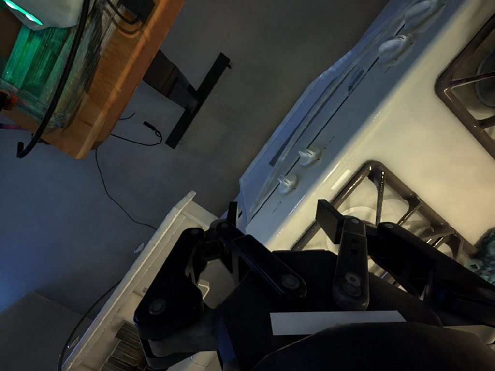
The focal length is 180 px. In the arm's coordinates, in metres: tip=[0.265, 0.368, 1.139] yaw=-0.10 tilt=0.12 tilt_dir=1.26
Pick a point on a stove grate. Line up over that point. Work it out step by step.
Stove grate: pixel (384, 175)
Going straight down, the gripper lands at: (244, 155)
Offset right in the picture ≈ 0.211 m
Offset up in the picture ≈ 0.004 m
Picture right, in the arm's axes = (cos(yaw), sin(yaw)) = (cos(-0.10), sin(-0.10)) = (0.995, -0.100)
Picture up, in the arm's axes = (-sin(yaw), cos(yaw)) = (0.100, 0.995)
Move = offset right * picture right + offset up * picture up = 0.211 * (0.995, -0.100) + 0.004 * (0.100, 0.995) = (0.210, -0.017) m
Target = tip + move = (0.265, 0.368) + (0.210, -0.017) = (0.475, 0.351) m
Distance to move = sqrt(0.210^2 + (-0.017)^2) = 0.211 m
Already lined up (within 0.02 m)? 0.211 >= 0.02, so no
